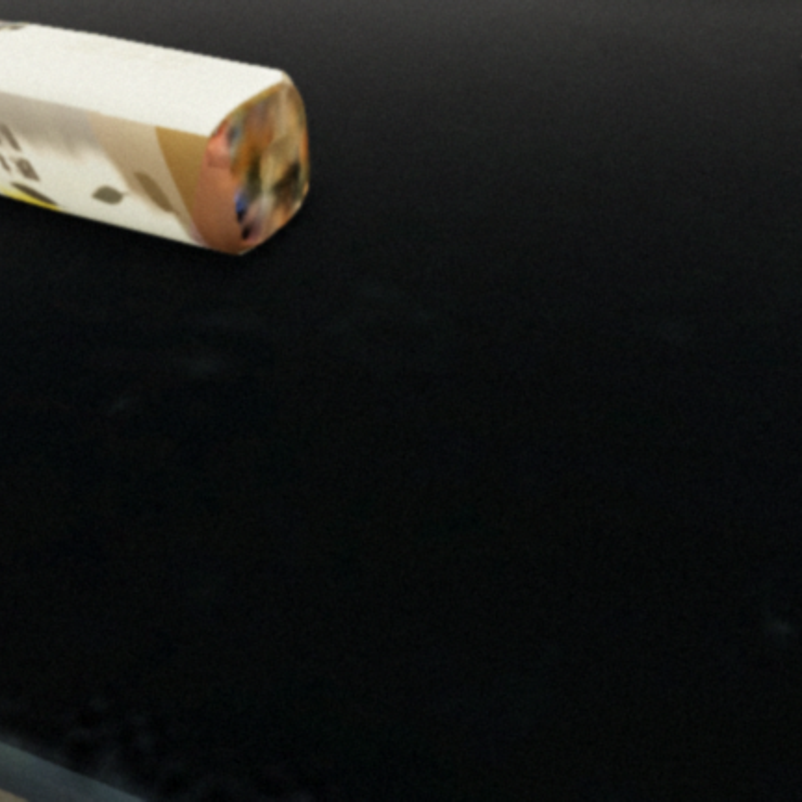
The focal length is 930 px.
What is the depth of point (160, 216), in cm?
34.0
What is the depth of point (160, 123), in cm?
31.8
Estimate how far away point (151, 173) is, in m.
0.329
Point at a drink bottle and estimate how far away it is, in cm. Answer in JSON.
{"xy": [121, 130], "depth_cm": 32.4}
